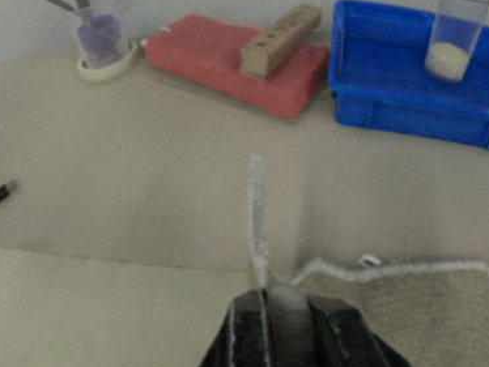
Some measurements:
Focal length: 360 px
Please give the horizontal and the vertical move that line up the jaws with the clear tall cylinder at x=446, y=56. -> right: 25.1 centimetres and up: 11.4 centimetres
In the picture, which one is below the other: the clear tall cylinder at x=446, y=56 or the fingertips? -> the fingertips
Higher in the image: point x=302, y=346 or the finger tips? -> the finger tips
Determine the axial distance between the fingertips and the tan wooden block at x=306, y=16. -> ~36.9 centimetres
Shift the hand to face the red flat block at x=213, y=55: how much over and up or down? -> left: 4.6 centimetres and up: 10.1 centimetres
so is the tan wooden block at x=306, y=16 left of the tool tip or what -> no
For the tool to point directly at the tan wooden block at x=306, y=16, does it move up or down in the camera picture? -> up
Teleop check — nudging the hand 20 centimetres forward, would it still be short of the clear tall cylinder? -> yes
